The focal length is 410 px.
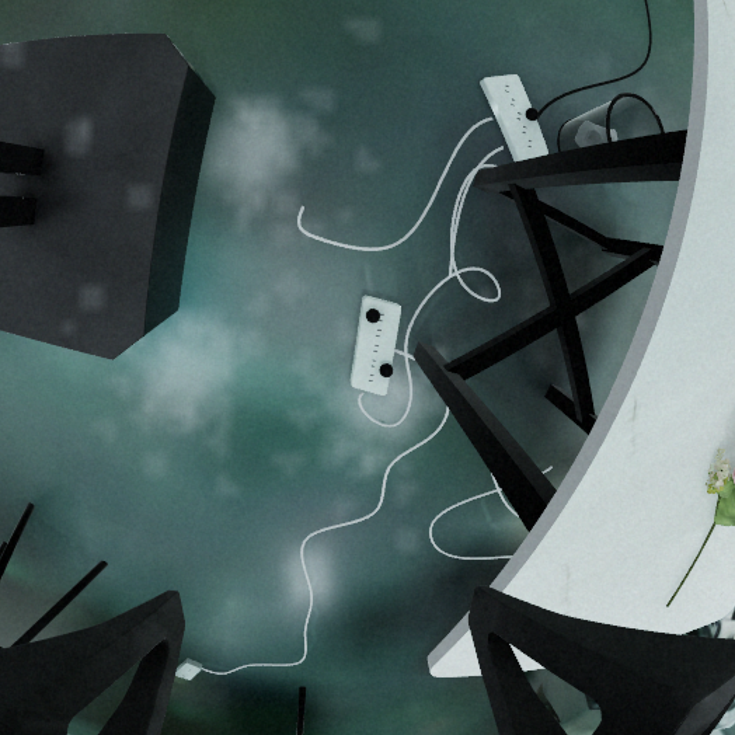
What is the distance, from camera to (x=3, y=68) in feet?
1.354

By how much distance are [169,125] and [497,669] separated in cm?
73.9

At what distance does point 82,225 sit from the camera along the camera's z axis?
56.6 cm

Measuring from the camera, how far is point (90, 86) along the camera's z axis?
0.477 m

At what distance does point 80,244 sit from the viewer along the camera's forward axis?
0.577m

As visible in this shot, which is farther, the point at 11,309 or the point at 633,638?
the point at 11,309

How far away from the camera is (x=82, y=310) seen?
61.9cm

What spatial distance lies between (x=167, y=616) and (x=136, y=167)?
693mm

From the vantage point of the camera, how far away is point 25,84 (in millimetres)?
442

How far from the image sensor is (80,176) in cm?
53.4

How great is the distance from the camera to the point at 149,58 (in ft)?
1.578

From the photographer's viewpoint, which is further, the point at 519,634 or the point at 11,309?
the point at 11,309

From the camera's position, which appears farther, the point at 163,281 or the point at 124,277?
the point at 163,281

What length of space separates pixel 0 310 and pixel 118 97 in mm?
488

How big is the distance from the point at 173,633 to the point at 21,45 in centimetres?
96.2

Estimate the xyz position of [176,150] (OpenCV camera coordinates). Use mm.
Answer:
(-319, -367, 578)

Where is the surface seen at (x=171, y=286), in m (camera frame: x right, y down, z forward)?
(-0.395, -0.160, 0.758)
